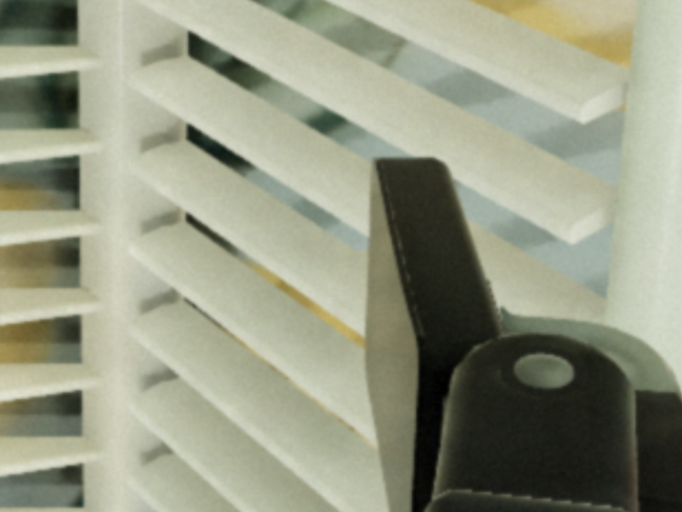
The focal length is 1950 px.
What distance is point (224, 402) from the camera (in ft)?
1.002

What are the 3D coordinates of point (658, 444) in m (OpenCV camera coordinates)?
(0.021, 0.012, 0.133)

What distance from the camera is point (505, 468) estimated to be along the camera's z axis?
0.120 m

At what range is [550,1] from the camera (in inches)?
13.09

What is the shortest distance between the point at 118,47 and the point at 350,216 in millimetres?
67

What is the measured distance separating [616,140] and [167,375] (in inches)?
3.49

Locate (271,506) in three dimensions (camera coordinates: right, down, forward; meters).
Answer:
(-0.011, 0.039, 0.306)

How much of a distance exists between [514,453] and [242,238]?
6.71 inches

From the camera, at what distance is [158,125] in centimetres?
31.8

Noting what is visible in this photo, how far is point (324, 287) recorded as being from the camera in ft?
0.904

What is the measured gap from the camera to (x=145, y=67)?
30.9 centimetres

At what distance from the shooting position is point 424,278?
0.486 ft

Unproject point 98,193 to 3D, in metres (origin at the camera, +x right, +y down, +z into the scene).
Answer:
(-0.041, -0.010, 0.325)

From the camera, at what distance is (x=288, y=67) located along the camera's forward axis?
269 mm

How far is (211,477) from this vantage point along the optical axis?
0.314 metres

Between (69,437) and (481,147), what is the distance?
0.430 ft
